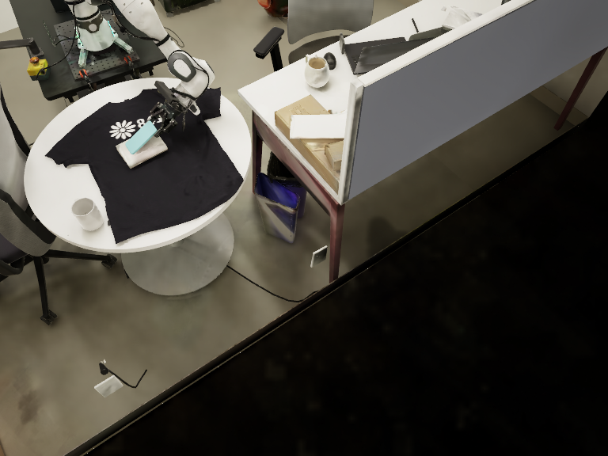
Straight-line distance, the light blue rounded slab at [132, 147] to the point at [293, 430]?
136 centimetres
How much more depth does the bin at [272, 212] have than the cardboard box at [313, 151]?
53 centimetres
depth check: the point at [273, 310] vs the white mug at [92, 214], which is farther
The point at [273, 310]
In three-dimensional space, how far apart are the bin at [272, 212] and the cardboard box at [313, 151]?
60 centimetres
